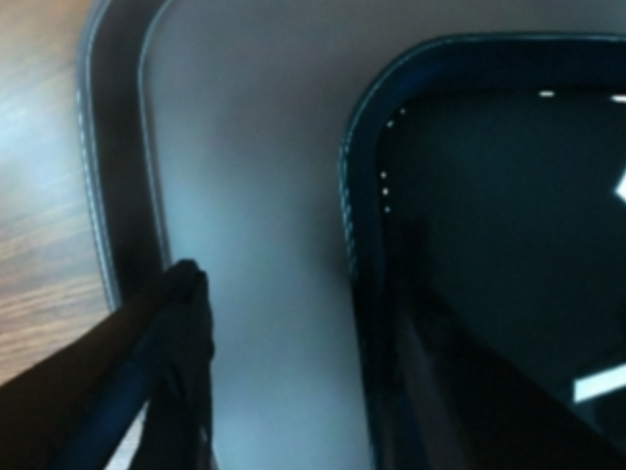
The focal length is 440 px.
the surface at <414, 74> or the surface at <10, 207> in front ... The surface at <414, 74>.
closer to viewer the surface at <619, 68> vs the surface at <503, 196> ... The surface at <619, 68>.
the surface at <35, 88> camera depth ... 12.0 cm.
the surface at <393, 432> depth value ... 6.9 cm.
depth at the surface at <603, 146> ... 9.9 cm.
